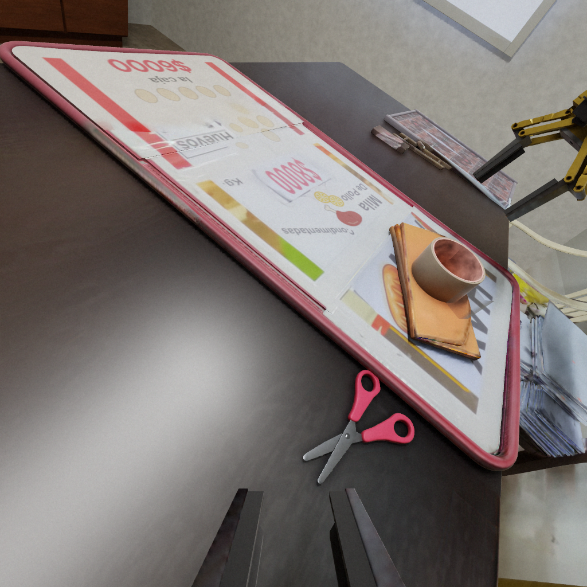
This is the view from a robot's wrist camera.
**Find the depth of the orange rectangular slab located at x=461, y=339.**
Approximately 40.1 centimeters.

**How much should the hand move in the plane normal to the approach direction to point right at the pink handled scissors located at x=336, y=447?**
Right by 3.9 centimeters, then down by 2.3 centimeters.

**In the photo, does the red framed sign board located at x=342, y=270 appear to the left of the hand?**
Nope.

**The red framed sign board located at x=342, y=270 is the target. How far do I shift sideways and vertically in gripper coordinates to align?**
Right by 6.7 centimeters, then up by 16.9 centimeters.

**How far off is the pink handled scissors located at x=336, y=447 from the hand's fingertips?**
Approximately 15.2 centimeters.

